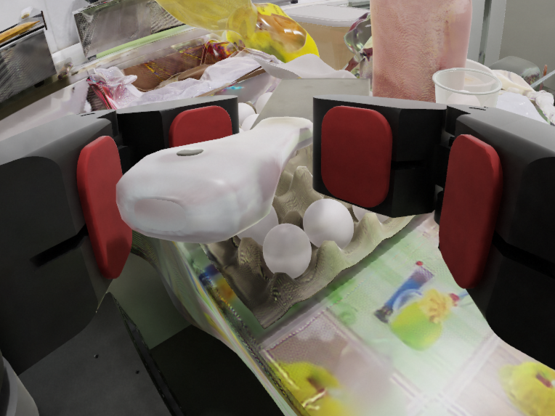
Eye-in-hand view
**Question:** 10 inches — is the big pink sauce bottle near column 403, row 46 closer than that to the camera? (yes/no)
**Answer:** No

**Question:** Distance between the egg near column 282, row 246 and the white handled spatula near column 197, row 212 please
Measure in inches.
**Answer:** 8.0 inches

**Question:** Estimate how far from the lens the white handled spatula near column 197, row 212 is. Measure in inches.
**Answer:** 2.5 inches

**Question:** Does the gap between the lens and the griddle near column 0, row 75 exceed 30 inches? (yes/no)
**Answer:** No

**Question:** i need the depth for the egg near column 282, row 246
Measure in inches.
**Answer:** 10.4 inches

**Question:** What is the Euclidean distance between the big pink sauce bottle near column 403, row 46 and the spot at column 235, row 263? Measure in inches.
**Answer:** 12.1 inches

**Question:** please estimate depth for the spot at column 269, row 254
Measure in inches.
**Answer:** 10.7 inches

